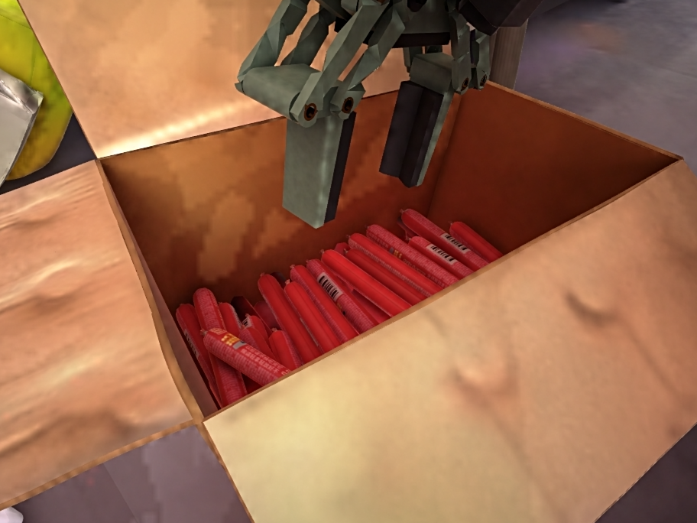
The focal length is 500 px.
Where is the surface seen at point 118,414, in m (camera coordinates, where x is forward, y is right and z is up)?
(0.186, -0.086, -0.057)

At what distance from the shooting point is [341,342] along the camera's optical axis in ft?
1.27

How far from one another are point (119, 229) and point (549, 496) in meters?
0.24

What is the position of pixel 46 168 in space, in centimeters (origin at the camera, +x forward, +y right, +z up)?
(52.1, -31.2, 9.6)

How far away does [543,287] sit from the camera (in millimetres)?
225

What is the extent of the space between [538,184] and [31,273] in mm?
337

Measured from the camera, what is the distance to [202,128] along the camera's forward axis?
1.105 feet

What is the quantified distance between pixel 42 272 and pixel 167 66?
143 millimetres

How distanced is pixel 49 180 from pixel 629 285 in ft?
1.08

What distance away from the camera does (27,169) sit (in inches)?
19.52

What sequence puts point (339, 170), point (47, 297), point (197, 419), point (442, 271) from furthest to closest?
point (442, 271), point (47, 297), point (339, 170), point (197, 419)

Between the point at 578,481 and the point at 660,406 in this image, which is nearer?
the point at 578,481

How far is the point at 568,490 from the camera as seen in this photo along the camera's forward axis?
0.624 feet

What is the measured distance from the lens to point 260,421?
0.18 metres

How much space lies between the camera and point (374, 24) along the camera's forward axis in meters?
0.17

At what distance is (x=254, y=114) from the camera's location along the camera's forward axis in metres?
0.35

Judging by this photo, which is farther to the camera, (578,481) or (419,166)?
(419,166)
